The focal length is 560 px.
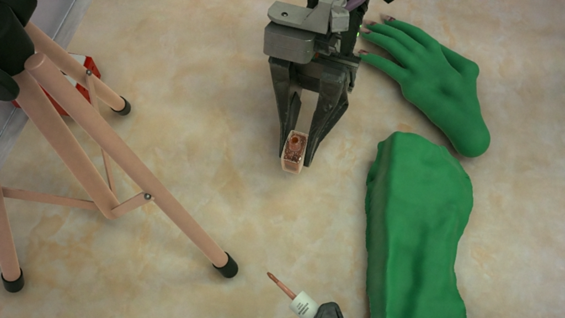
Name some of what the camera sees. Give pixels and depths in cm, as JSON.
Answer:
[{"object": "small bottle", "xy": [291, 153], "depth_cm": 55.8}, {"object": "white nail polish cap", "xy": [308, 305], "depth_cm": 38.1}, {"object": "pink music stand", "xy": [45, 71], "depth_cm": 33.4}, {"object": "green cloth", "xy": [406, 250], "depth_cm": 52.9}]

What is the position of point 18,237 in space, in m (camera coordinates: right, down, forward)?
(-0.279, 0.082, 0.587)

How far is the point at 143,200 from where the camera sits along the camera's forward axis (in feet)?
1.489

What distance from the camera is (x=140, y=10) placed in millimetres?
722

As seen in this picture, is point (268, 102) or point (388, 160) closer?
point (388, 160)

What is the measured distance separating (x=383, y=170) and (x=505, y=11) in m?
0.309

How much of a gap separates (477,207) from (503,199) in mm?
31

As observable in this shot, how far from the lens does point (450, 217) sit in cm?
53.1

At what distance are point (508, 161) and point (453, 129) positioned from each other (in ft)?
0.253

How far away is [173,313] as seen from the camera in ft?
1.801

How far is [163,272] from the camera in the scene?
0.568 m

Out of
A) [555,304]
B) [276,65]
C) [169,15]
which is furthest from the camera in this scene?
[169,15]

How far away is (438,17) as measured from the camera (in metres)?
0.710

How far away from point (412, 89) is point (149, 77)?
0.313m

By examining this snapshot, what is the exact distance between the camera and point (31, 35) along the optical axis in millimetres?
378

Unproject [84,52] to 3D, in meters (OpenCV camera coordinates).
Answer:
(-0.247, -0.132, 0.693)

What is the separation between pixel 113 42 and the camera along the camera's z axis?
69.9cm

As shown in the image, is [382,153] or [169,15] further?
[169,15]
